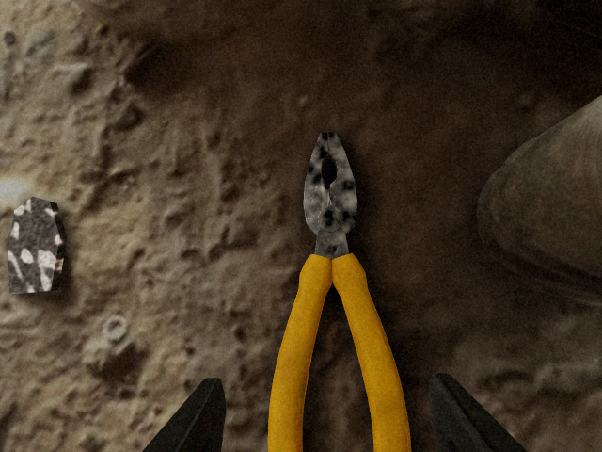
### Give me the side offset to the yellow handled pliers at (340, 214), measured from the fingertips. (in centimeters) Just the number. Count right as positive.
1.1

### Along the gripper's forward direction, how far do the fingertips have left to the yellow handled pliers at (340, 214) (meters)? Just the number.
0.075

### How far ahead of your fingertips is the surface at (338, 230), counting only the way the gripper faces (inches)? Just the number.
2.8

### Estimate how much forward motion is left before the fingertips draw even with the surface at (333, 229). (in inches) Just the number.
2.8

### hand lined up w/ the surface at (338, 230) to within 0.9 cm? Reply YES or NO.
NO

